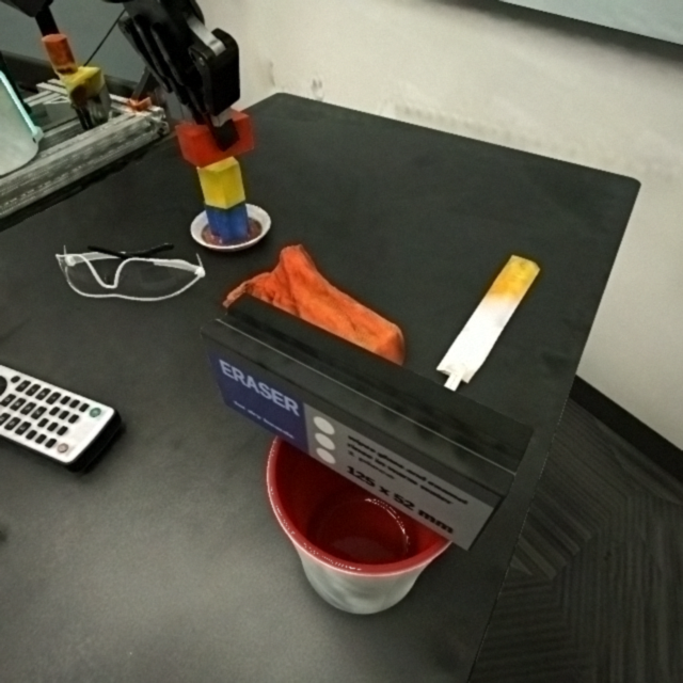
<question>How far is the clear safety glasses @ (x=144, y=278) from where the picture was taken?</question>
<answer>~412 mm.</answer>
<question>What's the distance from my viewpoint to the blue block @ (x=225, y=221)?</question>
<answer>~468 mm.</answer>
<question>how far is it the clear safety glasses @ (x=144, y=278) to the orange block @ (x=197, y=144)</question>
<answer>~128 mm.</answer>
<question>Not the pixel distance, the real one: how far is the point at (x=493, y=14) from the plate @ (x=197, y=233)?</question>
<answer>~951 mm.</answer>
<question>How far back from the lens is the flat white yellow strip @ (x=475, y=335)?</question>
<answer>~394 mm.</answer>
<question>Estimate the camera's range to the remote control @ (x=42, y=432).</question>
<answer>~310 mm.</answer>
<question>Which one's further back, the black rectangular block @ (x=326, y=384) or the point at (x=493, y=14)?</question>
<answer>The point at (x=493, y=14).</answer>
